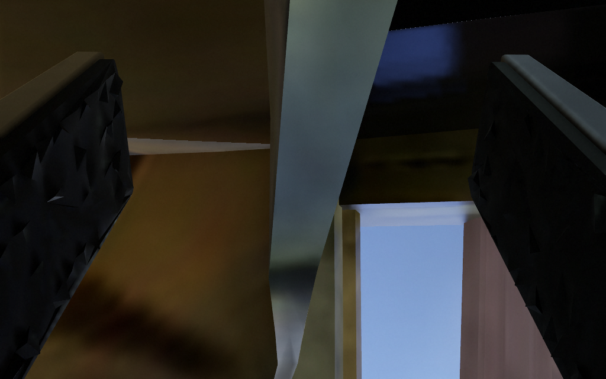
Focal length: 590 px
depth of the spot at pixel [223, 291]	23.9 centimetres.
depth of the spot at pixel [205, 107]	22.2 centimetres.
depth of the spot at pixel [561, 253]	6.1 centimetres.
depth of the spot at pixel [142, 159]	27.5 centimetres.
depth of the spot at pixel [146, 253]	24.7 centimetres.
